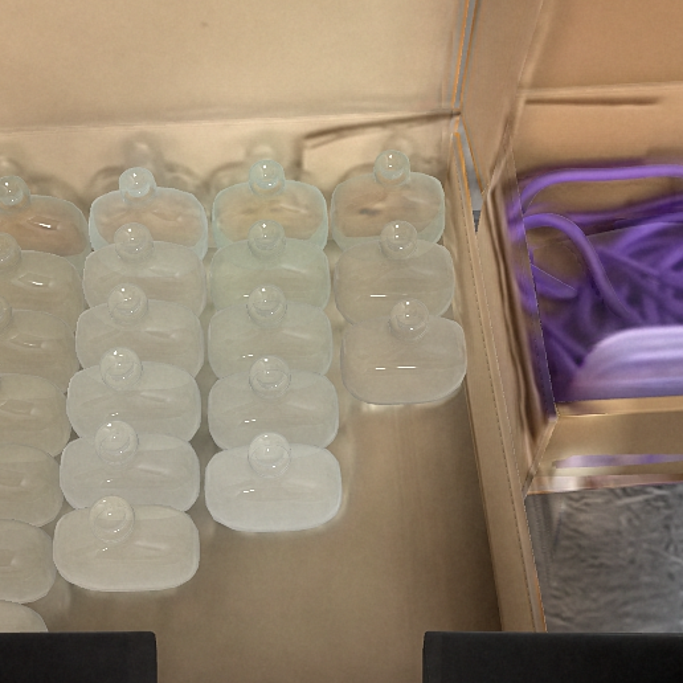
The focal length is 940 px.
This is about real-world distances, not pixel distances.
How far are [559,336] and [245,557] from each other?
4.67 inches

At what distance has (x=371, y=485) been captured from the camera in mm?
293

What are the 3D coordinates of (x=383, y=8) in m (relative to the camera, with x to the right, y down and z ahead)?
(0.011, -0.091, 0.257)

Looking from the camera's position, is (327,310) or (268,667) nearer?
(268,667)

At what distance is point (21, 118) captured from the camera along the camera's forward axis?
28.7cm

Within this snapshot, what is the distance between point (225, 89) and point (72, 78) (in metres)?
0.04

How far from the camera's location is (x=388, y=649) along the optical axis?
267 mm

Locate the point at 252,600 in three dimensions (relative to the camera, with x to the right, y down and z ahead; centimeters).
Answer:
(-2.6, 7.6, 27.4)

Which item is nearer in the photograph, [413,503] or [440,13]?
[440,13]

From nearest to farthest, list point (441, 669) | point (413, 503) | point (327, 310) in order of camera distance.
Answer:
point (441, 669), point (413, 503), point (327, 310)

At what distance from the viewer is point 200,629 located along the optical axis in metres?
0.27

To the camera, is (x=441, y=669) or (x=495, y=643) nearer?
(x=495, y=643)

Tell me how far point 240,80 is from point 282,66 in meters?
0.01

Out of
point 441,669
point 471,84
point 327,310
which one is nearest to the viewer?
point 441,669

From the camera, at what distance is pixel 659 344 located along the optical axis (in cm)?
28.3

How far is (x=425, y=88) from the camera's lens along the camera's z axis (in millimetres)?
294

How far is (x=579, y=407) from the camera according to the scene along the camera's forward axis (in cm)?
25.0

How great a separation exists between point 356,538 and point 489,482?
4.8cm

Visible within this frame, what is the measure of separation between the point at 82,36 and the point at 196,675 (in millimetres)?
181

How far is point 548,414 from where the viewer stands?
0.23 m

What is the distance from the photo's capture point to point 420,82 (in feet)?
0.96

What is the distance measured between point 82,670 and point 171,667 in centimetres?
19.9

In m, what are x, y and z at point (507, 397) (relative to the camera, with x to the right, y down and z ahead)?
(0.050, 0.017, 0.285)
